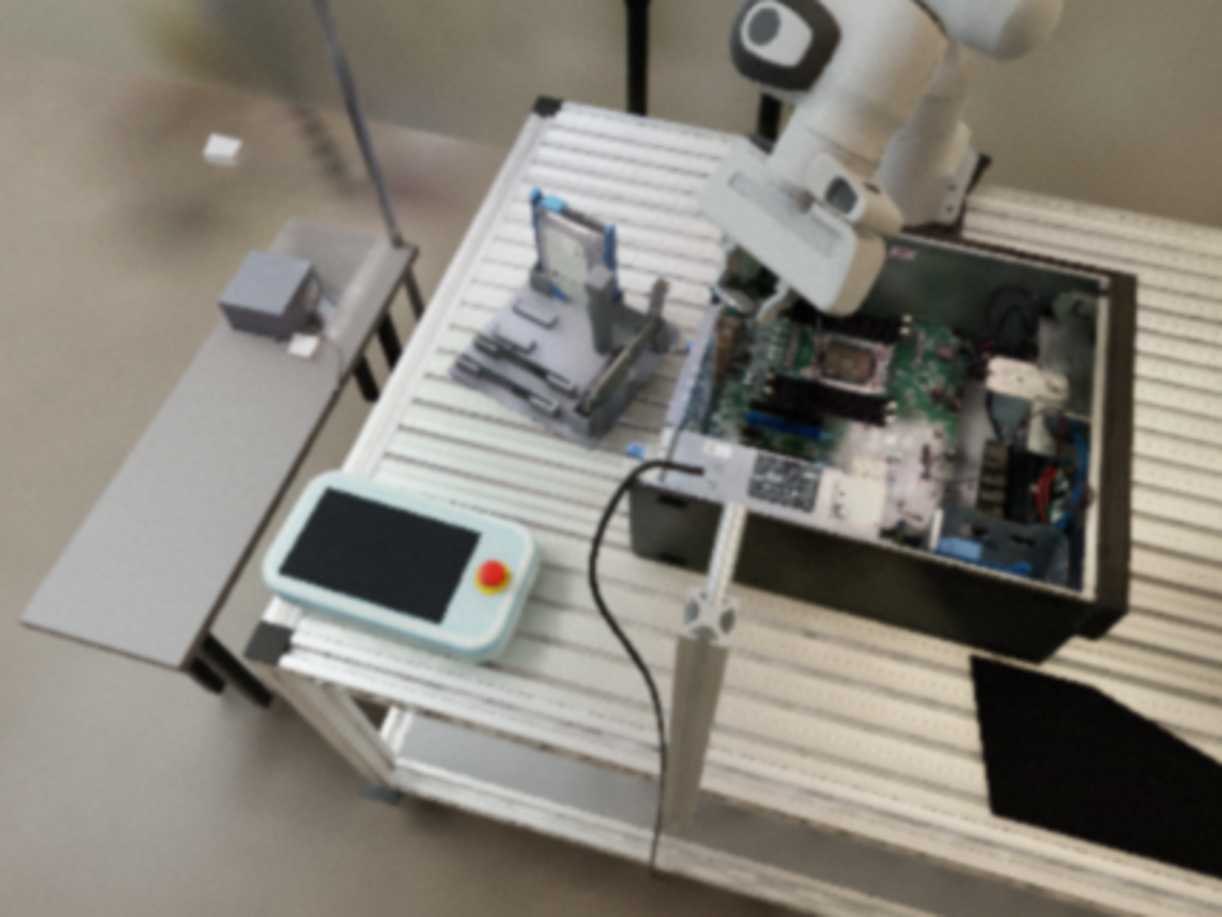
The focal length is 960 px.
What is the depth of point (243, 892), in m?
1.458
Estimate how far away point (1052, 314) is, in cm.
112.4
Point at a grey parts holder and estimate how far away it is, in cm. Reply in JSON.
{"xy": [556, 340], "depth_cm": 121.6}
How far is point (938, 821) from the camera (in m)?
0.910
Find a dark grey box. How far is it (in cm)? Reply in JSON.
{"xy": [280, 300], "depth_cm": 153.8}
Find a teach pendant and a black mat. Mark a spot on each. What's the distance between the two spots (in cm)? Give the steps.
Teach pendant: at (380, 562), depth ≈ 99.7 cm
Black mat: at (1152, 795), depth ≈ 92.2 cm
Offset in the image plane ≈ 79.2 cm
Depth offset = 99.7 - 92.2 = 7.5 cm
Straight-line distance = sqrt(offset in the image plane^2 + depth offset^2) = sqrt(79.2^2 + 7.5^2) = 79.6 cm
